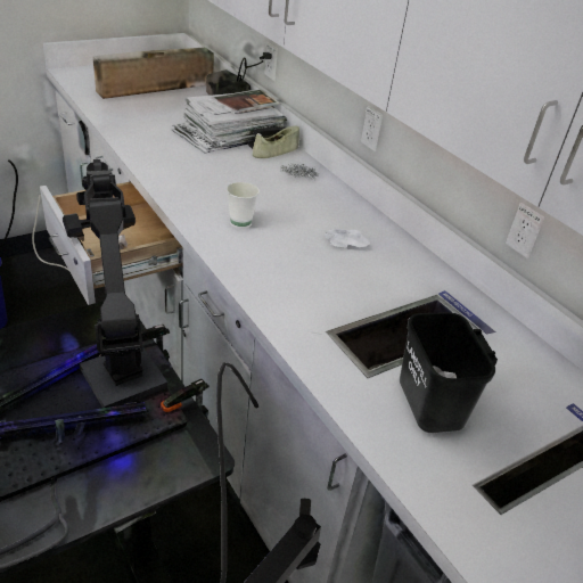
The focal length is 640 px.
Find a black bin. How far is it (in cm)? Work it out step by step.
Location: (445, 397)
Opposite edges: (439, 432), (456, 313)
Apparent size = √((456 - 439)² + (432 - 313)²) = 120 px
Actual size ≈ 24.2 cm
Depth = focal length × actual size / apparent size = 640 × 24.2 / 120 = 129.1 cm
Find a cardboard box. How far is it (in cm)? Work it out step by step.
Location: (122, 72)
Opposite edges: (94, 77), (214, 65)
Apparent size = √((214 - 94)² + (77 - 65)²) = 121 px
Actual size ≈ 47.3 cm
Depth = focal length × actual size / apparent size = 640 × 47.3 / 121 = 250.2 cm
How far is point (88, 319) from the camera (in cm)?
155.0
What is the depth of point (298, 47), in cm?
157.5
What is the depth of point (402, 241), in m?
1.824
